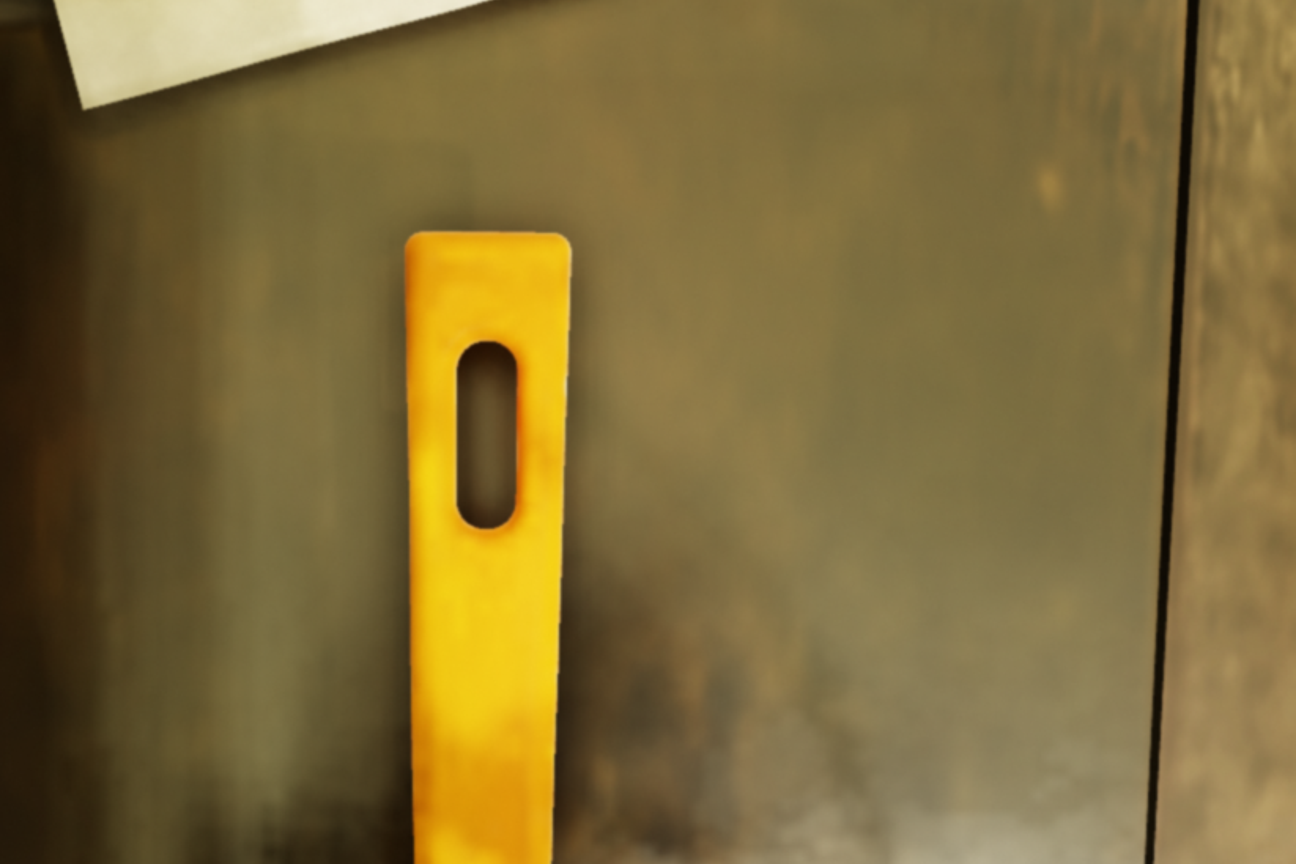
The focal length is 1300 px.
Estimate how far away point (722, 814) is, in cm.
21.5
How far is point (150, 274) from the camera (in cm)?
20.5
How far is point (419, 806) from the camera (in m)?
0.185
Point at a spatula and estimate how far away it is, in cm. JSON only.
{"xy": [487, 630], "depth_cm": 18.0}
